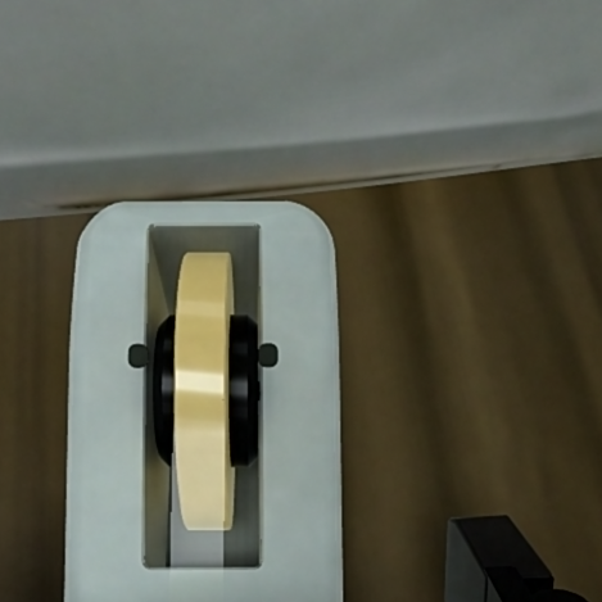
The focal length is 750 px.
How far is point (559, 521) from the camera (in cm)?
17.8
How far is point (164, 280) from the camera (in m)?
0.165
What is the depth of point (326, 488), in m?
0.139
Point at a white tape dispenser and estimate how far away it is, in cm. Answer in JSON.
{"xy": [182, 470], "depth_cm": 12.3}
